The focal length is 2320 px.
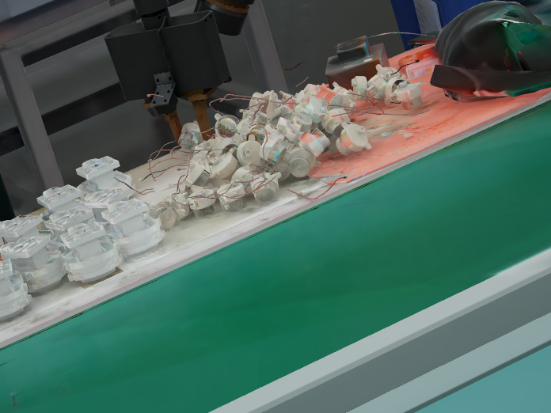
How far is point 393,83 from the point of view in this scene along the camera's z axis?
2.860m

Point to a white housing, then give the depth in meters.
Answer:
[133, 231], 2.660 meters

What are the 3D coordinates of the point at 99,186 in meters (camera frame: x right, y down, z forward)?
(-0.217, -0.025, 2.852)

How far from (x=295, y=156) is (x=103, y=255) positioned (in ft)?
0.914

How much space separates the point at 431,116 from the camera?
9.228ft

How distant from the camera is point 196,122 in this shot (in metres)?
2.949

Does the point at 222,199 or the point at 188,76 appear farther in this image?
the point at 188,76

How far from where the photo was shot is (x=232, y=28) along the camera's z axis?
3.153 m

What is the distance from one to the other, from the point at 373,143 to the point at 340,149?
59 mm

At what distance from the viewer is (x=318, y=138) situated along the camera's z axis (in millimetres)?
2738

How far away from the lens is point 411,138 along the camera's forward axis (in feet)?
9.040

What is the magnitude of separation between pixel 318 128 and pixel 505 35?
0.252 m

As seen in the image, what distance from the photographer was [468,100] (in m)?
2.820

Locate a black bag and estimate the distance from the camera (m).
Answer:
[490,56], 2.803 m

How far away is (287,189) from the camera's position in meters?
2.686

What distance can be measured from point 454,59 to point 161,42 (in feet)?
1.200

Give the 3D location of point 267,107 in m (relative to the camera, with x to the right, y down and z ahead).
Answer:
(-0.010, -0.120, 2.800)

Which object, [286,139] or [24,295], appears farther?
[286,139]
